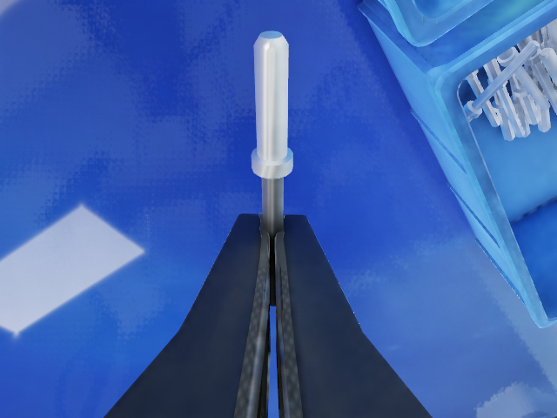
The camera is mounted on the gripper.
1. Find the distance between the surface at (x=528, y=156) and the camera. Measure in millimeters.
Measured from the camera, the surface at (x=528, y=156) is 208mm away.
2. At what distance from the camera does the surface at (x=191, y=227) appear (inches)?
Along the camera's viewing axis, the surface at (x=191, y=227) is 8in out.
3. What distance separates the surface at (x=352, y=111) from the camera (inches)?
Along the camera's viewing axis, the surface at (x=352, y=111) is 7in out.
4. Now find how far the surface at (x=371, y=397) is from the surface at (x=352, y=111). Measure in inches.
Measured point to point, the surface at (x=352, y=111) and the surface at (x=371, y=397) are 5in apart.
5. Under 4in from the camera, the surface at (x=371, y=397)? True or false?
true
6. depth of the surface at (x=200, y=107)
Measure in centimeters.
The surface at (x=200, y=107) is at a depth of 16cm.
